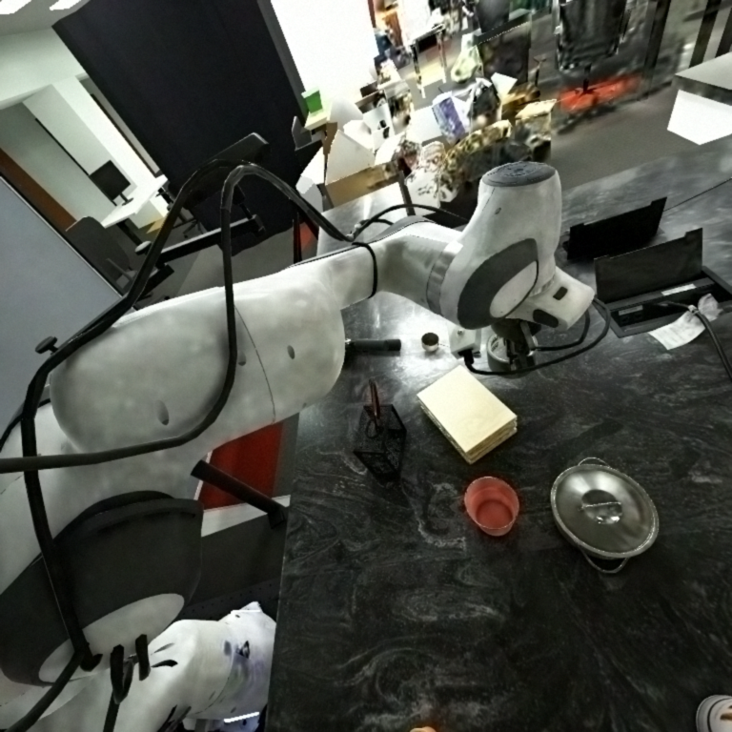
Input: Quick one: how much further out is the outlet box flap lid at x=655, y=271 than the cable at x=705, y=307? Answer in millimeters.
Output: ~104mm
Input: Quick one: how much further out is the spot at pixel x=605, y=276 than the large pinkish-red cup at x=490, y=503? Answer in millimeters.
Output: ~159mm
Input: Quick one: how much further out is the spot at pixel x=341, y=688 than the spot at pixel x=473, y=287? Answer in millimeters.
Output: ~152mm
